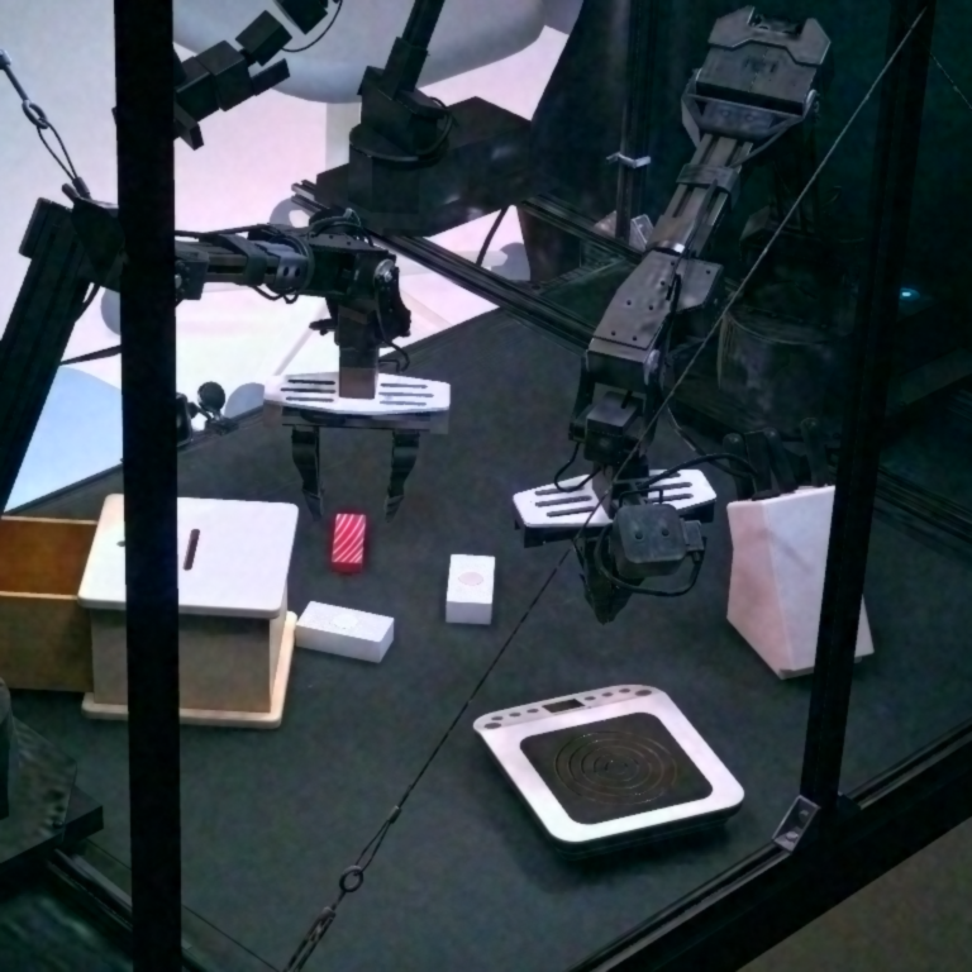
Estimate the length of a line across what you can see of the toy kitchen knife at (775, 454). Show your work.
Actual size ≈ 5.4 cm
Opposite edges: (767, 428), (789, 493)
Apparent size = √((789 − 767)² + (493 − 428)²) = 69 px
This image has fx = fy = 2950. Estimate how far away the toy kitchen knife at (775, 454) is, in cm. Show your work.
Distance = focal length × actual size ÷ apparent size = 2950 × 5.4 ÷ 69 = 230.9 cm
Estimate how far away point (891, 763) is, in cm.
222.3
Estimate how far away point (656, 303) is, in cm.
215.5
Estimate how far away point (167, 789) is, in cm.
158.5
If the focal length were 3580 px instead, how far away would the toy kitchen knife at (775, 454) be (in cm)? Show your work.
Distance = focal length × actual size ÷ apparent size = 3580 × 5.4 ÷ 69 = 280.2 cm
